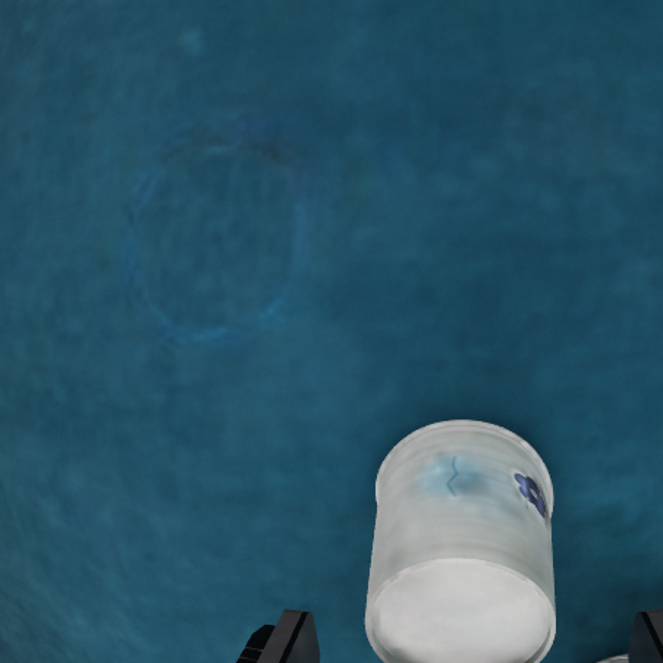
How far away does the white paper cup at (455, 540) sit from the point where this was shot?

Depth: 5.2 inches.

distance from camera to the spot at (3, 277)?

Close to 10.2 inches.

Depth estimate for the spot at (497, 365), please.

The camera is 7.7 inches from the spot at (497, 365).

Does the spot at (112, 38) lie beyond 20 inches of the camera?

No.

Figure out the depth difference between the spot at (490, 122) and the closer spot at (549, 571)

It's 1.9 inches deeper.

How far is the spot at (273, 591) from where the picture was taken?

Roughly 9.6 inches.

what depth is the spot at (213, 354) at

Looks like 9.0 inches.

